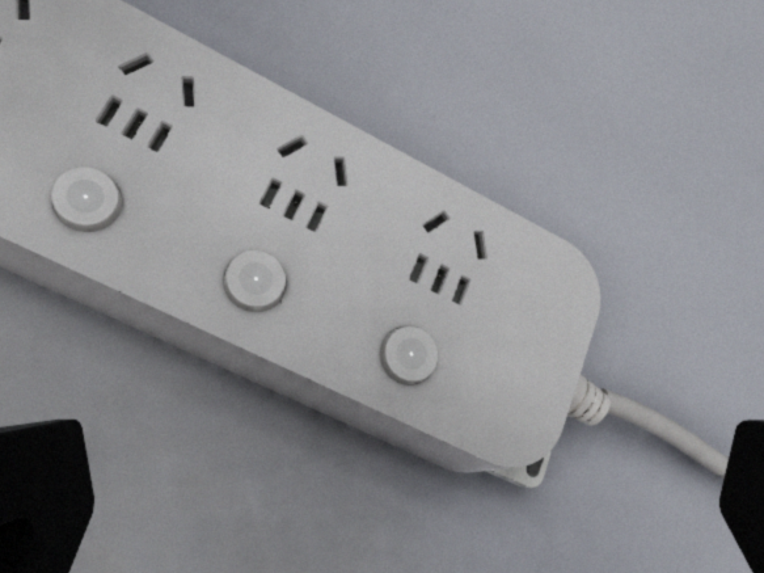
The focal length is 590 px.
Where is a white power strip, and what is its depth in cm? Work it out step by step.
Pixel: (452, 283)
Edge pixels: (164, 340), (280, 85)
Span in the image = √((280 − 164)² + (340 − 85)²) = 280 px
Actual span ≈ 7.2 cm
Distance from the camera = focal length × actual span / span in the image = 590 × 7.2 / 280 = 15.2 cm
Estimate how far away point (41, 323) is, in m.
0.156
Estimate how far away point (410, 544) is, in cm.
17.0
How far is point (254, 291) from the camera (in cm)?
13.9
